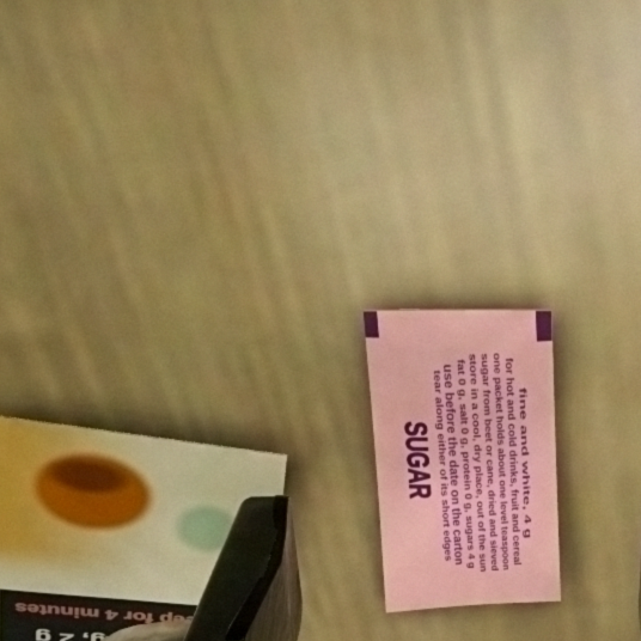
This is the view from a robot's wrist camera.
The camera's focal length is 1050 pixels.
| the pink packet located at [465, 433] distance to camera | 0.195m. |
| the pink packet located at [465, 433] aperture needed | 0.034m. |
